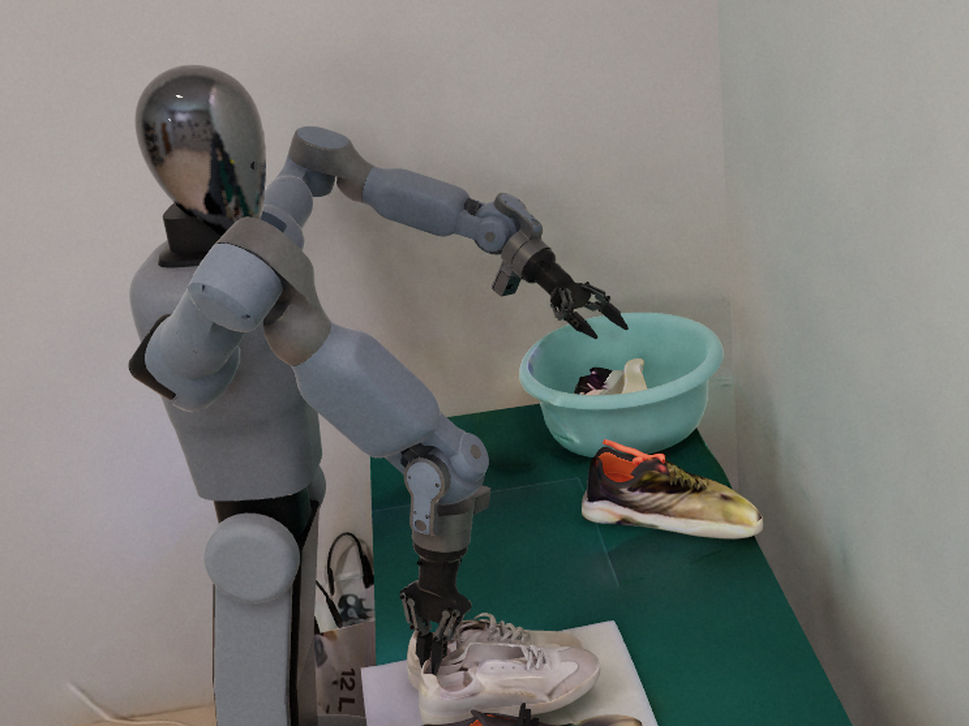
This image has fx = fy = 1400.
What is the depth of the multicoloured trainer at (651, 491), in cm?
225.4
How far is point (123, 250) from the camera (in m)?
2.708
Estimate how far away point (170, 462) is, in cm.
290.6
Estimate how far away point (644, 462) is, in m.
2.261
